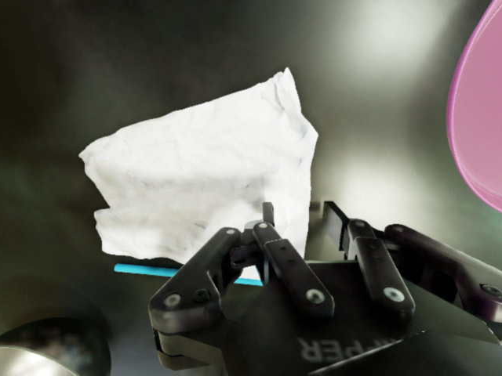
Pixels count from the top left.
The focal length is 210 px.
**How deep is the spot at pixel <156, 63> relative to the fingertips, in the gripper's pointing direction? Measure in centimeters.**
1.9 cm

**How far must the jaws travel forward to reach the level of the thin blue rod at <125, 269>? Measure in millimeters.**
19 mm

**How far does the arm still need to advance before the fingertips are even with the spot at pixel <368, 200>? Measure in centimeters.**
0.8 cm

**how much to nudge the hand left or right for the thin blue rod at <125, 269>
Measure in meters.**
left 0.162 m

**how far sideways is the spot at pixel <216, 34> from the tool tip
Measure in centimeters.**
left 5.9 cm

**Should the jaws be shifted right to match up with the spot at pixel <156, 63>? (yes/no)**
no

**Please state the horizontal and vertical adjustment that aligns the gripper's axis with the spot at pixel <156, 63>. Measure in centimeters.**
left 10.4 cm, up 11.0 cm

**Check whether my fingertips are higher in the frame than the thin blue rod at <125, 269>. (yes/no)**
yes

